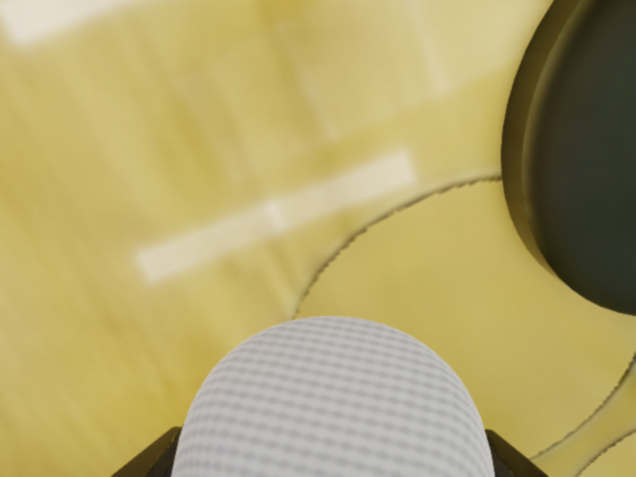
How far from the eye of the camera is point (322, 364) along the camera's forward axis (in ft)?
0.214

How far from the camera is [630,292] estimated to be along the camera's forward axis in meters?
0.144

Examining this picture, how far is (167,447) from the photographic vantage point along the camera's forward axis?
0.086 meters

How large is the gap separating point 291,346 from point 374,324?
0.013 meters

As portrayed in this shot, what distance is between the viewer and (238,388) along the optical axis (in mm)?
62

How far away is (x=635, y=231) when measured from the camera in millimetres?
132

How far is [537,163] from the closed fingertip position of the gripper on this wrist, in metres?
0.086

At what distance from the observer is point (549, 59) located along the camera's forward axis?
4.66 inches

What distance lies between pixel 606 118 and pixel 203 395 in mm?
112

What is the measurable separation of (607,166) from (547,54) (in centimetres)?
3.2

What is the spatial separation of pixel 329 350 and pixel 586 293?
0.357ft

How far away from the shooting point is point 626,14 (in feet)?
0.370

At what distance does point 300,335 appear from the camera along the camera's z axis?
0.071m

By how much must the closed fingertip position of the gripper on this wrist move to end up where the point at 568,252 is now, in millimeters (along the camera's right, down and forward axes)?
(66, -37, 41)

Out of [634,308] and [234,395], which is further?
[634,308]

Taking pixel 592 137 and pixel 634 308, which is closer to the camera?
pixel 592 137

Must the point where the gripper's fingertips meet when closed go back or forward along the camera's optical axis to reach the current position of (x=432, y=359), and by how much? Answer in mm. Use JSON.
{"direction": "back", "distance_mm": 29}

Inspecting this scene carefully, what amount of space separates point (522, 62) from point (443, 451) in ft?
0.352

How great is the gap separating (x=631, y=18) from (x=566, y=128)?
0.087 feet

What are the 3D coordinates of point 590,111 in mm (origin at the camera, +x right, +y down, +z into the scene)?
(65, -30, 120)

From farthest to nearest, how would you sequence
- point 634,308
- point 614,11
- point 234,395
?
point 634,308
point 614,11
point 234,395

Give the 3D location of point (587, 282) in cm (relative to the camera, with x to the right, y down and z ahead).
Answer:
(7.7, 1.3, 14.2)

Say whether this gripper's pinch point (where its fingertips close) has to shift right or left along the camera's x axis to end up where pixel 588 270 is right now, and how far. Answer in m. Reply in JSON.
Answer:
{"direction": "right", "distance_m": 0.073}

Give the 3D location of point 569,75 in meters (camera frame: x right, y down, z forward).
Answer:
(0.059, -0.038, 0.118)

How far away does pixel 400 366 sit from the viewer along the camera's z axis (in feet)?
0.214

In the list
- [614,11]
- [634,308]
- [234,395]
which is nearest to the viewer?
[234,395]

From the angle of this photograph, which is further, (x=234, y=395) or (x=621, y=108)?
(x=621, y=108)
